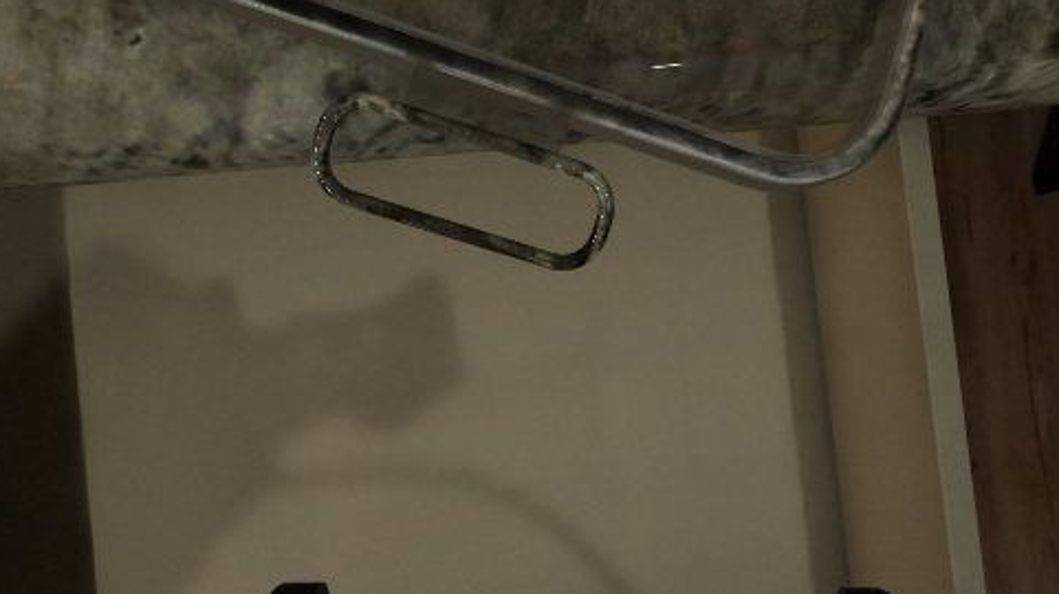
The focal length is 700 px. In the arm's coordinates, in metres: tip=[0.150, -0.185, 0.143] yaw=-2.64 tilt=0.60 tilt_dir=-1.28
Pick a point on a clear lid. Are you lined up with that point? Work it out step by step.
Clear lid: pixel (776, 12)
Going straight down, the gripper lands at: (520, 413)
Gap right in the image ≈ 0.052 m
Gap up in the image ≈ 0.114 m
Image right, in the arm's axes = (cos(yaw), sin(yaw)) = (cos(-2.64), sin(-2.64)) = (-0.877, -0.481)
Image up, in the arm's axes = (-sin(yaw), cos(yaw)) = (0.481, -0.877)
Move = gap right × image right + gap up × image up = 0.052 × (-0.877, -0.481) + 0.114 × (0.481, -0.877) = (0.009, -0.125) m
New position = tip + move = (0.150, -0.185) + (0.009, -0.125) = (0.159, -0.310) m
Length of the move = √(0.009² + (-0.125)²) = 0.125 m
Lined up (within 0.02 m)? 0.125 ≥ 0.02, so no
